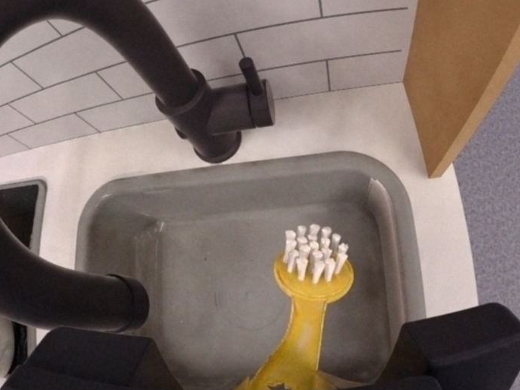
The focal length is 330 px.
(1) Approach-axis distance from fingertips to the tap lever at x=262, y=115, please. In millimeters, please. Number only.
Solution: 84
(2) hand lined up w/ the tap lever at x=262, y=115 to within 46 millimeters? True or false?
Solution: False.
